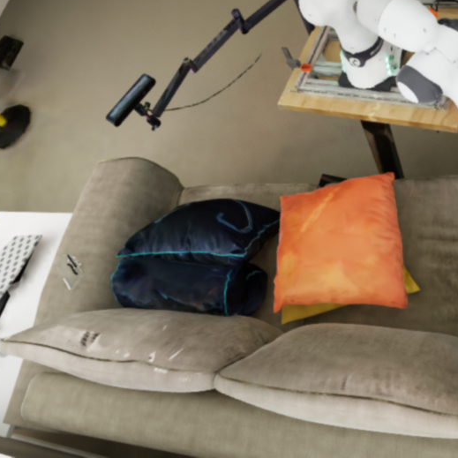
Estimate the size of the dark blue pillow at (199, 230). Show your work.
Real size ≈ 42.1 cm
Opposite edges: (146, 225), (273, 237)
Apparent size = √((273 − 146)² + (237 − 225)²) = 128 px
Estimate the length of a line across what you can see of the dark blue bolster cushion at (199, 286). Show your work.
Real size ≈ 48.7 cm
Opposite edges: (110, 281), (266, 291)
Apparent size = √((266 − 110)² + (291 − 281)²) = 156 px
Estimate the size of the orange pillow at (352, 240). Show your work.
Real size ≈ 36.4 cm
Opposite edges: (278, 244), (401, 239)
Apparent size = √((401 − 278)² + (244 − 239)²) = 123 px
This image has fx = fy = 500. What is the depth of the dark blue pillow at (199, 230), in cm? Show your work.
Distance from the camera = focal length × real size ÷ apparent size = 500 × 42.1 ÷ 128 = 164.5 cm
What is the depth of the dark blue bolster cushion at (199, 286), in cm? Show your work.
Distance from the camera = focal length × real size ÷ apparent size = 500 × 48.7 ÷ 156 = 156.1 cm
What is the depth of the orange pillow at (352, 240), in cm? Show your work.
Distance from the camera = focal length × real size ÷ apparent size = 500 × 36.4 ÷ 123 = 148.0 cm
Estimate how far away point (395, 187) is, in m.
1.731
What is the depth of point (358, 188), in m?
1.514
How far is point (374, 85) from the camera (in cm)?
150.9
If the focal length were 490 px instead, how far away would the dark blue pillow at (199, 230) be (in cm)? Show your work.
Distance from the camera = focal length × real size ÷ apparent size = 490 × 42.1 ÷ 128 = 161.2 cm
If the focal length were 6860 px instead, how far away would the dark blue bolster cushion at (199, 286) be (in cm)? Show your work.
Distance from the camera = focal length × real size ÷ apparent size = 6860 × 48.7 ÷ 156 = 2141.6 cm
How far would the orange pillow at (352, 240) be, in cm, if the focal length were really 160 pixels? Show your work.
Distance from the camera = focal length × real size ÷ apparent size = 160 × 36.4 ÷ 123 = 47.3 cm
